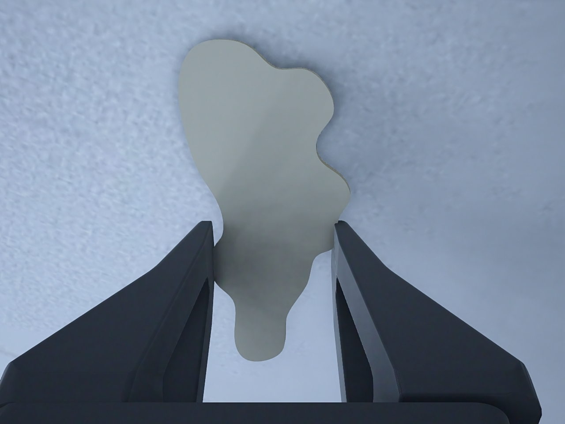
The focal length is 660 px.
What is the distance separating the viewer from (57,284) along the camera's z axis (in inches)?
8.90

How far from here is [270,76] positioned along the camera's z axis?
0.15 meters

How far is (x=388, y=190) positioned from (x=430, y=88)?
33 millimetres

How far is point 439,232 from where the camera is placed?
18.9 centimetres

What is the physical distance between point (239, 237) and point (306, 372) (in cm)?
9.3

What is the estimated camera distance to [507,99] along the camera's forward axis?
0.524 feet

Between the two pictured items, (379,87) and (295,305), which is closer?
(379,87)

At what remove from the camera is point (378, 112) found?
16.7 cm

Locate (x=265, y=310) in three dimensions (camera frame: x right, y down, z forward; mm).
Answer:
(-4, 25, 169)

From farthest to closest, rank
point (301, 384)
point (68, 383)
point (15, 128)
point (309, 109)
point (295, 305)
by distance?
point (301, 384)
point (295, 305)
point (15, 128)
point (309, 109)
point (68, 383)

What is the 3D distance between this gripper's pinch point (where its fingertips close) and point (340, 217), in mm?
30

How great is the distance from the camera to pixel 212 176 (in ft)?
0.52

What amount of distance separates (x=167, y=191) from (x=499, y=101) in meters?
0.09

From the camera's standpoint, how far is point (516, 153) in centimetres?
16.9

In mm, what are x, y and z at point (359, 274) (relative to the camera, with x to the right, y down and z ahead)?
(15, 12, 127)

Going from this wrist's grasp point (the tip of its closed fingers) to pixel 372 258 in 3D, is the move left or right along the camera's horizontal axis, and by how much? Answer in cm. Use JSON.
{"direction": "right", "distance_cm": 2.1}

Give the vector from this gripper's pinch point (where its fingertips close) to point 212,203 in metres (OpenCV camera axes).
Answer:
(-0.018, -0.010, 0.025)

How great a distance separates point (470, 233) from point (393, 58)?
59 mm

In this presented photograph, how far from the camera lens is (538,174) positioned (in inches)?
6.78

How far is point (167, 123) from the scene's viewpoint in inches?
6.98

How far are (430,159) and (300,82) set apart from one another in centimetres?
4.4

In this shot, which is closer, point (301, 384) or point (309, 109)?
point (309, 109)

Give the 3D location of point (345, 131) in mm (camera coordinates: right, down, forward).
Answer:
(16, -21, 172)

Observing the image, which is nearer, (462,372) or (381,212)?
(462,372)

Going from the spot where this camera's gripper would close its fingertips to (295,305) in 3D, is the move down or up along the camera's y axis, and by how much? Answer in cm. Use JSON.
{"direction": "down", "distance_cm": 2.4}

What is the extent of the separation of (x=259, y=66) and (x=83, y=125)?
0.06m

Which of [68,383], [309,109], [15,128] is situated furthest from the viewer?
[15,128]
